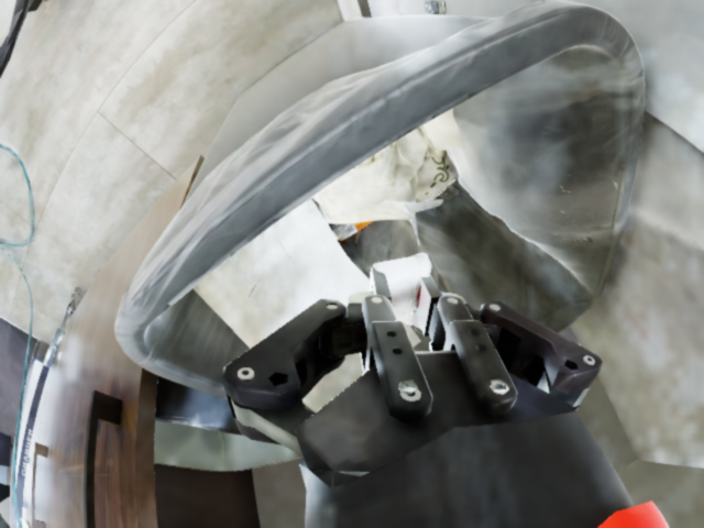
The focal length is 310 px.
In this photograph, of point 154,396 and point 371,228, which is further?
point 371,228

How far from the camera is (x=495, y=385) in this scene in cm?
7.4

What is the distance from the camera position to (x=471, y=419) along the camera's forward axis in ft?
0.231

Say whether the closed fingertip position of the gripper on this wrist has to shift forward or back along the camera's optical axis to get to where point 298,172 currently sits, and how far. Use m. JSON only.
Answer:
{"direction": "back", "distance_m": 0.058}

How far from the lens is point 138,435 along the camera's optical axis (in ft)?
0.619

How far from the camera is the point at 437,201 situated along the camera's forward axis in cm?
32.0

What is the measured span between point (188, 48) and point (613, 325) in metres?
0.858

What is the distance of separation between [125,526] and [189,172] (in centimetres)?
53.4

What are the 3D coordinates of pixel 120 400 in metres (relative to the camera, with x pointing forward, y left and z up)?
(0.225, 0.228, -0.135)

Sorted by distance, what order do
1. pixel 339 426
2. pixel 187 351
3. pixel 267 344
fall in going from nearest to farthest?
pixel 339 426 < pixel 267 344 < pixel 187 351

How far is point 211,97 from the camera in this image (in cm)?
52.5

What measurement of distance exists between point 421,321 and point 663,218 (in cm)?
22.1

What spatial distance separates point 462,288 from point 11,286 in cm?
145.7

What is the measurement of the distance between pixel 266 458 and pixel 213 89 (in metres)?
0.806

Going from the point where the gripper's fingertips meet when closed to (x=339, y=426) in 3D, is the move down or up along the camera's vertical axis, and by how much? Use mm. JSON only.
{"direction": "down", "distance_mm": 30}

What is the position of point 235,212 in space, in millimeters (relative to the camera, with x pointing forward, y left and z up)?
(122, 48, 21)

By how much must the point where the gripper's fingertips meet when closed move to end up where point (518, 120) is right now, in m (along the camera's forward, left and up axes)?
(0.013, -0.096, 0.116)

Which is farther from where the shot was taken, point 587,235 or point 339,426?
point 587,235

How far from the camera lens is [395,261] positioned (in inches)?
6.44

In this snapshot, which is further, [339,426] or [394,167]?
[394,167]

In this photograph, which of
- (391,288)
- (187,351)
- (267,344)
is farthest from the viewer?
(187,351)

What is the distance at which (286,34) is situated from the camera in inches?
18.56

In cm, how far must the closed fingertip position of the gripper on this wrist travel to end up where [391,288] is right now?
1.8

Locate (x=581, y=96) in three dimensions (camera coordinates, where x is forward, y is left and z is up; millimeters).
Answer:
(137, -144, 105)

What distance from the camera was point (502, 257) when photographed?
0.432m

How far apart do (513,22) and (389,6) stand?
554mm

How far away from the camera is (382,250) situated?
0.472 meters
